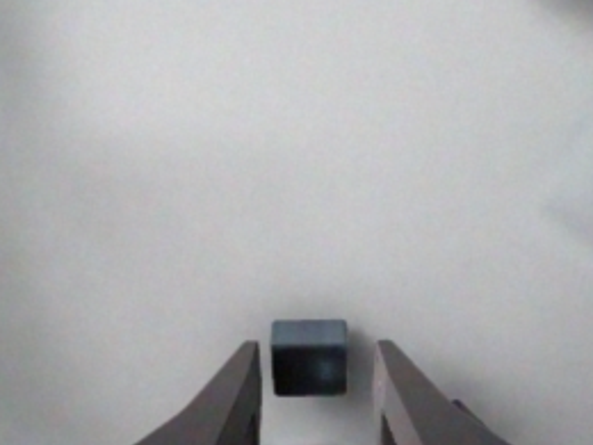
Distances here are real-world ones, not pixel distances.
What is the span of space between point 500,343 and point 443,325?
1.6 centimetres

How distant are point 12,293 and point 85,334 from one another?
0.019 meters

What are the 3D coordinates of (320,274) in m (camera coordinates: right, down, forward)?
(0.005, 0.011, 0.116)

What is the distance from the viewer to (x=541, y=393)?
0.440 ft

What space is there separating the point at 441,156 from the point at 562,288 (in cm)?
4.5

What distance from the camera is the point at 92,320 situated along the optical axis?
124 millimetres

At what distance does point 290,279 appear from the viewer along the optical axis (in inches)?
4.60

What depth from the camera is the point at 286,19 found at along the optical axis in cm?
9.2

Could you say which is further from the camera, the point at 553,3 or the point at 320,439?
the point at 320,439

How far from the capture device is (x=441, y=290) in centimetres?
11.8

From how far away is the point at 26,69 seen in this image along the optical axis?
96mm

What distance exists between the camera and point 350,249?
11.3cm

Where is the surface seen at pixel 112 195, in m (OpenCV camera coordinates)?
(-0.036, -0.005, 0.108)

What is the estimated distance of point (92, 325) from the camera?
0.124 m

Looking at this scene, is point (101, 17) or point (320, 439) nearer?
point (101, 17)

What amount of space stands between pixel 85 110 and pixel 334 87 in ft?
0.150
